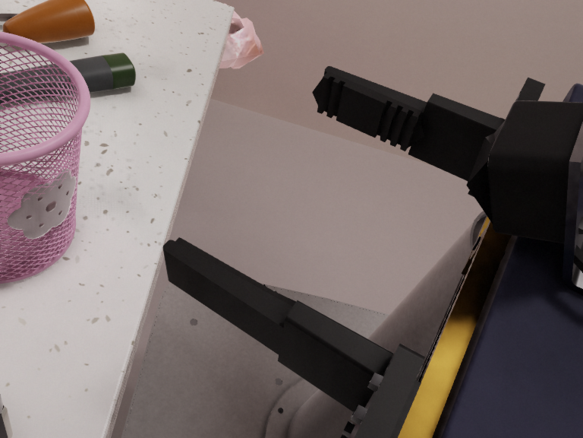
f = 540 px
Depth order question: does the pink mesh utensil cup located at (x=30, y=217) come after the point at (x=437, y=351) going away from the camera? Answer yes or no.
Answer: yes
How much distance separates the camera from the point at (x=307, y=430)? Measure in cm. Just the number.
Answer: 73.6
nearer the camera? the point at (x=45, y=144) or the point at (x=43, y=222)
Answer: point at (x=45, y=144)
What's the range from the camera to the point at (x=247, y=425)? Measure in cm. Just the number.
Answer: 81.2
please estimate depth for the point at (x=545, y=141)
Measure in cm. Just the number.
Answer: 11.2
how far between the pink mesh utensil cup located at (x=30, y=217) and the point at (x=545, y=141)
Measure in cm. Just the number.
Answer: 21.8
Taking depth into account, what's the distance between the point at (x=307, y=430) and the point at (x=437, y=351)? Measure in cm. Just the number.
Answer: 66.9
